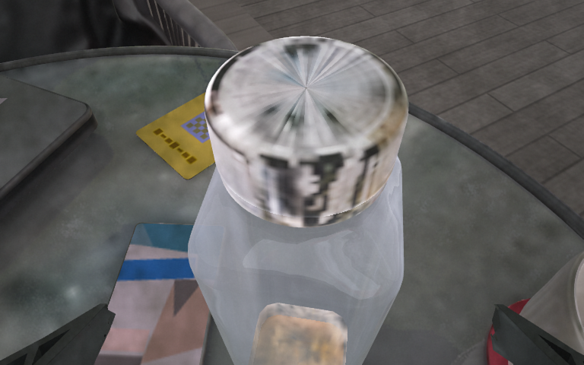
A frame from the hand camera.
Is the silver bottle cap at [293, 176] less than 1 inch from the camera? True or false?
false
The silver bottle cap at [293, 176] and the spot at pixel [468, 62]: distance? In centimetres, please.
approx. 187.2 centimetres
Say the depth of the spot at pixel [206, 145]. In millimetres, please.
approx. 325 millimetres
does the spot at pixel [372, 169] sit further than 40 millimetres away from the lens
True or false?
true
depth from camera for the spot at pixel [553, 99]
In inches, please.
approx. 60.2 inches
